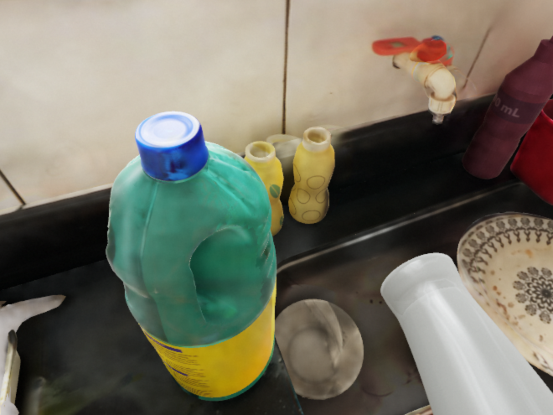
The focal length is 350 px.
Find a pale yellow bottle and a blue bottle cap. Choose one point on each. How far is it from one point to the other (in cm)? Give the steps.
Pale yellow bottle: pixel (314, 184), depth ≈ 44.0 cm
Blue bottle cap: pixel (173, 153), depth ≈ 16.6 cm
Difference across the image ≈ 8.8 cm
Depth difference = 44.0 − 16.6 = 27.4 cm
Total distance = √(difference across the image² + depth difference²) = √(8.8² + 27.4²) = 28.8 cm
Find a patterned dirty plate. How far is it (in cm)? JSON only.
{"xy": [519, 287], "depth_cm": 53.1}
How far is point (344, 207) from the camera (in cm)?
52.4
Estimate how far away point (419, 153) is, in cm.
57.2
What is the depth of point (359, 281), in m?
0.594
